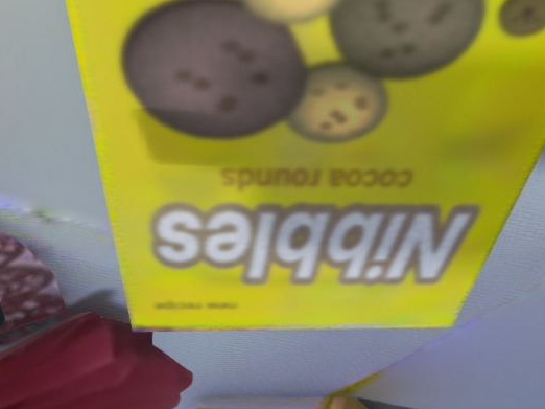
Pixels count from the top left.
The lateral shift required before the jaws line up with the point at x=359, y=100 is 0.6 centimetres to the right.
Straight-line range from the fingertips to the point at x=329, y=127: 4.3 centimetres.
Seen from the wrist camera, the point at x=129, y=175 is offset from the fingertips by 3.9 centimetres to the left.
